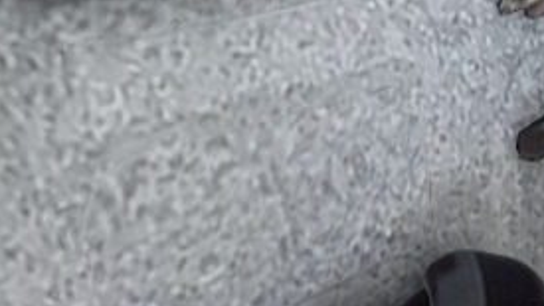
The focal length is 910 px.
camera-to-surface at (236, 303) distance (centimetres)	29.4
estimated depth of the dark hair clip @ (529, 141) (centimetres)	38.2
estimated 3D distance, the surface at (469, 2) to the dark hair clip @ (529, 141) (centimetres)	6.8
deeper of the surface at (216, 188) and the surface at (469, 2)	surface at (469, 2)
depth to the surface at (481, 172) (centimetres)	36.9
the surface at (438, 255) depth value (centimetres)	35.6
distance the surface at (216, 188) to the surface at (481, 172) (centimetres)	13.3
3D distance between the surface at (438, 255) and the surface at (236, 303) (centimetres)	9.9
